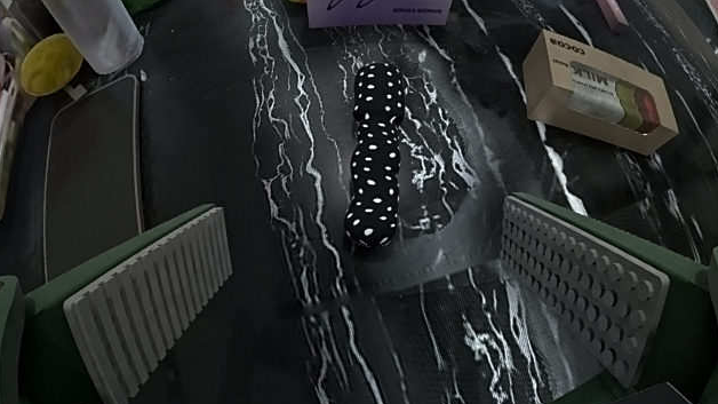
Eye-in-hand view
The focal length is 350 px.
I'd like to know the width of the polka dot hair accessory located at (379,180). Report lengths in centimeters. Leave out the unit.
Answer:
2.2
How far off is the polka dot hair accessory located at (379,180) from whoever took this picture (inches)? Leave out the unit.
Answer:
6.0
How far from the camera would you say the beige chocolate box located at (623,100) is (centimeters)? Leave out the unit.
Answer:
16.5
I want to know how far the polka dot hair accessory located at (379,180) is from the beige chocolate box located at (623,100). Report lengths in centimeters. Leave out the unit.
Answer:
15.2
